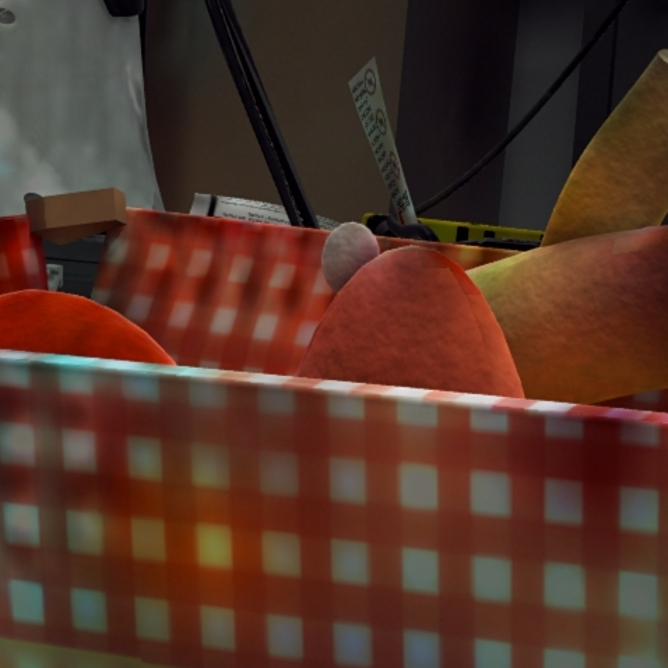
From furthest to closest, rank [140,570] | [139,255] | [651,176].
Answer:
[139,255] > [651,176] > [140,570]

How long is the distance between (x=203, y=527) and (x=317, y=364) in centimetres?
5.1

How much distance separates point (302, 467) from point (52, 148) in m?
0.935

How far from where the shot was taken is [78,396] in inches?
18.70

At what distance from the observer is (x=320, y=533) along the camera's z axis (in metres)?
0.463

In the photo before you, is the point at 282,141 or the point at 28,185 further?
the point at 28,185

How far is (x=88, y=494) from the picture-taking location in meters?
0.478

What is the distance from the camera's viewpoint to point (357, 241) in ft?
1.700

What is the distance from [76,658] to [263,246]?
19.2 centimetres

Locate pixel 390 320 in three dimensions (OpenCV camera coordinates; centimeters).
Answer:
(0.8, -0.2, 50.8)

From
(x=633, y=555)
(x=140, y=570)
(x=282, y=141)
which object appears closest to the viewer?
(x=633, y=555)

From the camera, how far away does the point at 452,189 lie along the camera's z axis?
1756 mm

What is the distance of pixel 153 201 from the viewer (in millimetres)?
1431

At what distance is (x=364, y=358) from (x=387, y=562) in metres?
0.057

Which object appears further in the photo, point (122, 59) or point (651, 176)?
point (122, 59)

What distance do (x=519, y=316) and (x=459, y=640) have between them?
10.7 cm

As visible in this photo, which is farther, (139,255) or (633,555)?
(139,255)

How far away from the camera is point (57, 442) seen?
0.479 meters

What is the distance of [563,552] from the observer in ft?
1.466

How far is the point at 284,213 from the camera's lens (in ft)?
4.915

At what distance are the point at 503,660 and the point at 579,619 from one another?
13 mm

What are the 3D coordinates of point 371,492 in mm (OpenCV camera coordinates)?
(5, 21, 458)

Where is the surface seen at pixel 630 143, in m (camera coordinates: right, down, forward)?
(0.048, -0.031, 0.549)
